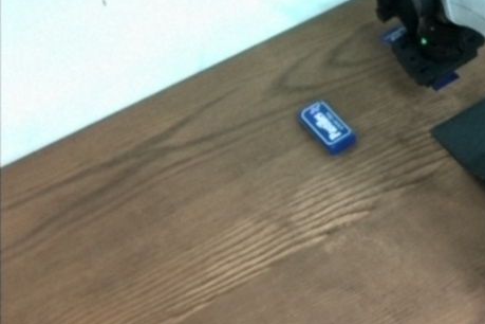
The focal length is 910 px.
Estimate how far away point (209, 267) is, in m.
1.099
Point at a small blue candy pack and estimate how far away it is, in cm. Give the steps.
Position in the image: (322, 115)
Opposite edges: (306, 107), (347, 148)
Span in pixels = sqrt((347 - 306)^2 + (148 - 107)^2) = 58 px
Actual span: about 8.1 cm
Distance = focal length * actual span / span in pixels = 910 * 8.1 / 58 = 127.1 cm
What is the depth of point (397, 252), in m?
1.088
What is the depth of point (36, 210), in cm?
118.5
